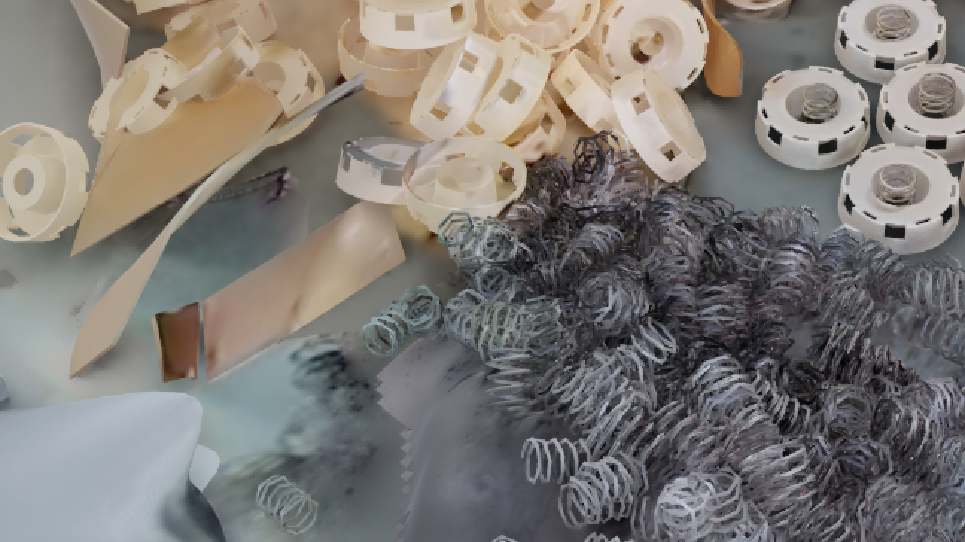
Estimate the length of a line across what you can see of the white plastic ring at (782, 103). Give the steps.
True span ≈ 6.9 cm
Edges: (756, 117), (869, 117)
Span in the image = 869 − 756 = 113 px
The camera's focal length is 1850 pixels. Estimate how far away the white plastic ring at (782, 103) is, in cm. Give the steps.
Distance = focal length × true span / span in the image = 1850 × 6.9 / 113 = 113.0 cm
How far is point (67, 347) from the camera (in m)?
1.002
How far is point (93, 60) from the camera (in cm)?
116.4
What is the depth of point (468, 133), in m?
1.027
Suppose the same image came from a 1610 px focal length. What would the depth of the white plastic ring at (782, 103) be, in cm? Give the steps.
Distance = focal length × true span / span in the image = 1610 × 6.9 / 113 = 98.3 cm
